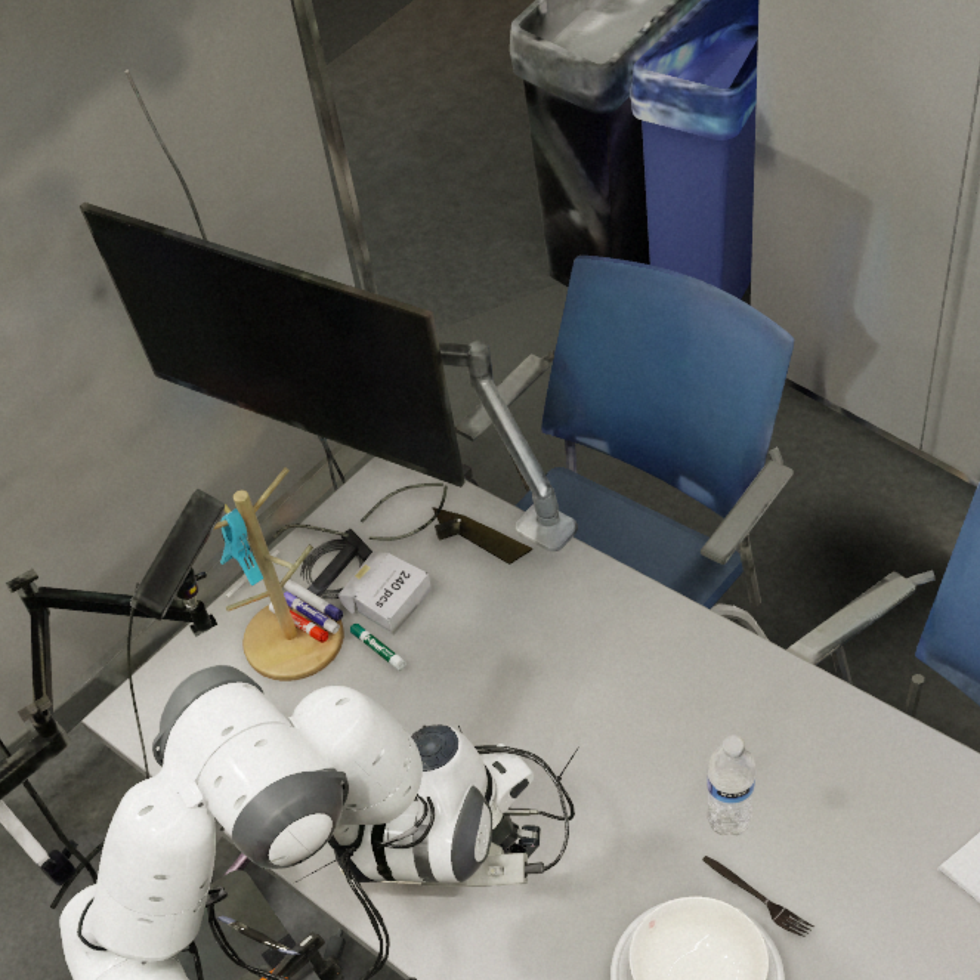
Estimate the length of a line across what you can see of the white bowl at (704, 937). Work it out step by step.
Actual size ≈ 17.6 cm
Edge pixels: (629, 962), (768, 962)
Size in the image = 768 − 629 = 139 px
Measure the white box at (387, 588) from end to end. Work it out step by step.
Actual size ≈ 11.3 cm
Edge pixels: (365, 616), (408, 563)
Size in the image = √((408 − 365)² + (616 − 563)²) = 68 px
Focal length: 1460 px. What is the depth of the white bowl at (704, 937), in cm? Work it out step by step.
Distance from the camera = focal length × actual size ÷ size in the image = 1460 × 17.6 ÷ 139 = 184.9 cm
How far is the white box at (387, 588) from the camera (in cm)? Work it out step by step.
Distance from the camera = focal length × actual size ÷ size in the image = 1460 × 11.3 ÷ 68 = 242.6 cm
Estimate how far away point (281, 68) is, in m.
2.774
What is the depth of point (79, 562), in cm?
300.0
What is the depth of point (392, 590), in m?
2.381
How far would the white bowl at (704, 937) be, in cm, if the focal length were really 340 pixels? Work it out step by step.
Distance from the camera = focal length × actual size ÷ size in the image = 340 × 17.6 ÷ 139 = 43.1 cm
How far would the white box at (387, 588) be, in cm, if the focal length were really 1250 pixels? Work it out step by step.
Distance from the camera = focal length × actual size ÷ size in the image = 1250 × 11.3 ÷ 68 = 207.7 cm
